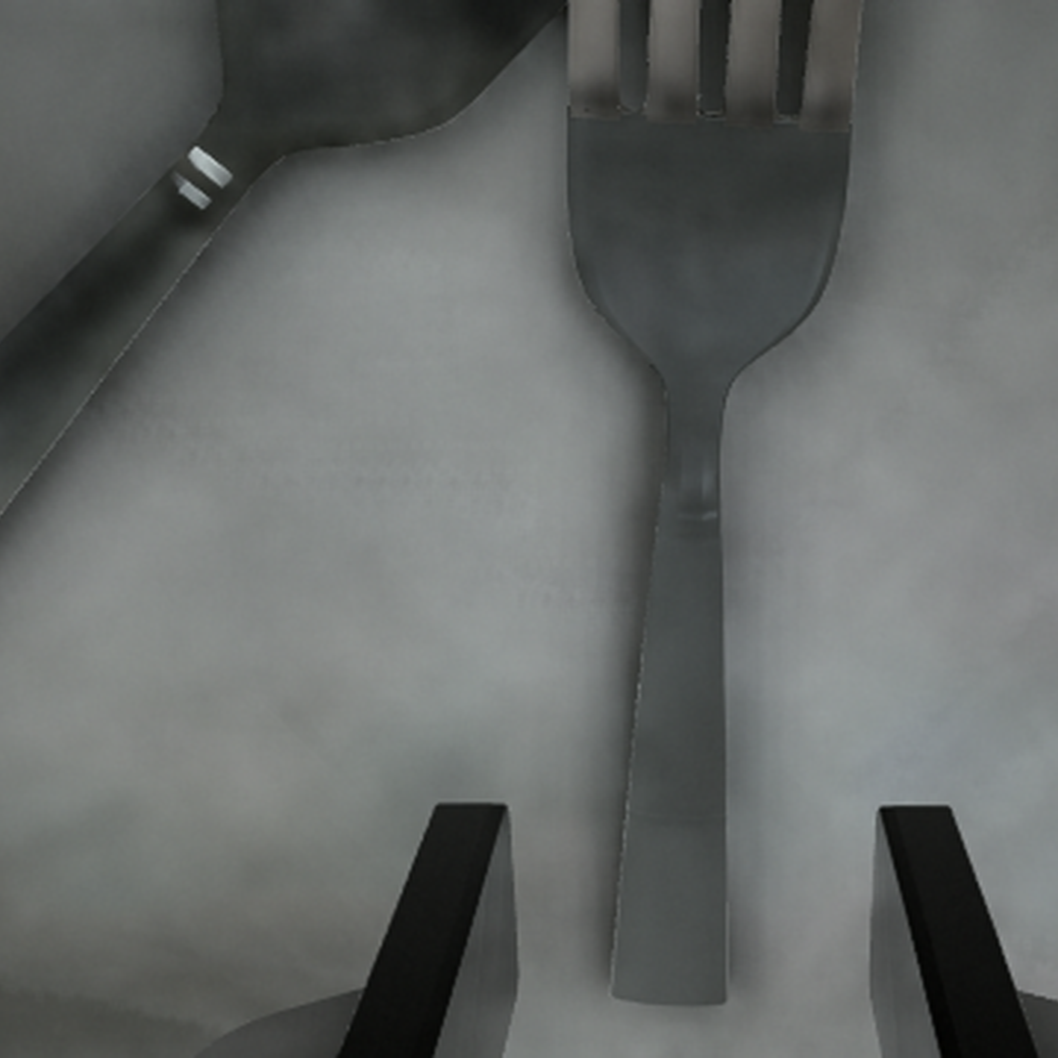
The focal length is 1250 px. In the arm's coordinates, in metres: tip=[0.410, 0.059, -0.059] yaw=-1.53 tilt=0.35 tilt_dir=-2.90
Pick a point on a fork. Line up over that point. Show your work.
Fork: pixel (689, 192)
Going straight down, the gripper lands at: (676, 640)
Gap right in the image ≈ 0.002 m
Gap up in the image ≈ 0.053 m
Image right, in the arm's axes = (cos(yaw), sin(yaw)) = (cos(-1.53), sin(-1.53)) = (0.041, -0.999)
Image up, in the arm's axes = (-sin(yaw), cos(yaw)) = (0.999, 0.041)
Move = gap right * image right + gap up * image up = 0.002 * (0.041, -0.999) + 0.053 * (0.999, 0.041) = (0.053, 0.000) m
Target = tip + move = (0.410, 0.059) + (0.053, 0.000) = (0.463, 0.059) m
Length of the move = sqrt(0.053^2 + 0.000^2) = 0.053 m
Lined up before moving (within 0.02 m)? 0.053 >= 0.02, so no
